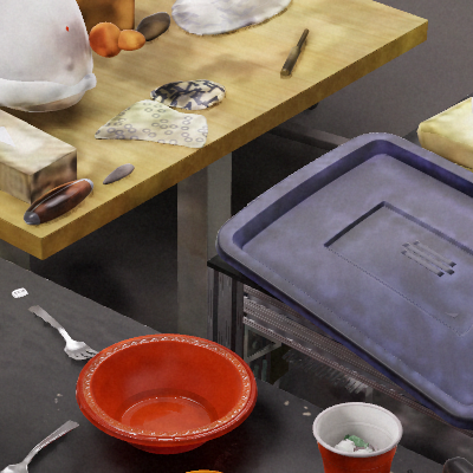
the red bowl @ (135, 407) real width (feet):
0.6
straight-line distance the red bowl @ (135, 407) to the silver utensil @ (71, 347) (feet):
0.4
